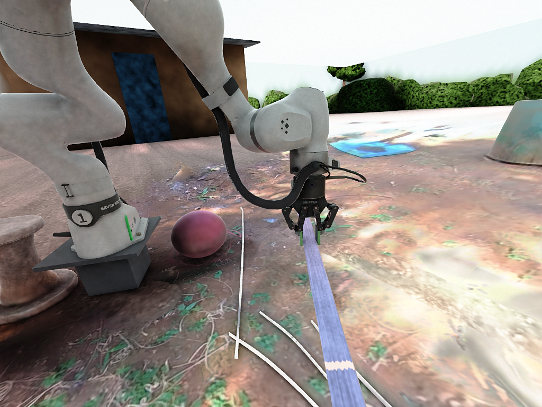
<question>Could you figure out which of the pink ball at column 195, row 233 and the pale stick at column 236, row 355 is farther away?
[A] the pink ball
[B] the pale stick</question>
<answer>A</answer>
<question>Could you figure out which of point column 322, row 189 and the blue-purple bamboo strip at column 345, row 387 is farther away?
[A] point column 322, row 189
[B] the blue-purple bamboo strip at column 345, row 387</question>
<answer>A</answer>
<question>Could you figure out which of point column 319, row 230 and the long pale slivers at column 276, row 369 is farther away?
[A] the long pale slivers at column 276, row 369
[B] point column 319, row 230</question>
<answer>B</answer>
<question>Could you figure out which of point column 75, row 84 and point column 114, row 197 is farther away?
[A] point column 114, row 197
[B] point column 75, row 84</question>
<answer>A</answer>
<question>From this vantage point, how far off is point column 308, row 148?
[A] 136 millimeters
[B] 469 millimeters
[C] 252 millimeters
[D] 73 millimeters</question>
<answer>B</answer>
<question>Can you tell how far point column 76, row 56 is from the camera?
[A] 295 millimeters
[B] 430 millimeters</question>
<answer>B</answer>
